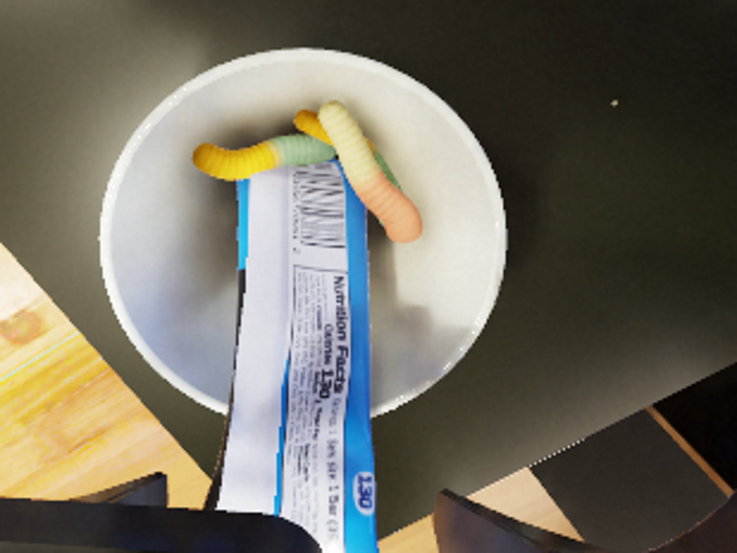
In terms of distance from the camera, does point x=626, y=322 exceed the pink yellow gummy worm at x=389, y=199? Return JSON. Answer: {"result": true}
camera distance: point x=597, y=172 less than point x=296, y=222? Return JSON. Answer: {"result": false}
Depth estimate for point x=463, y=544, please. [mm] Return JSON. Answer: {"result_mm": 136}
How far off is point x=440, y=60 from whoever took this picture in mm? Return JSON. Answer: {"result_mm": 188}
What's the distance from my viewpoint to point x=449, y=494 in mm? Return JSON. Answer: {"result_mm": 150}
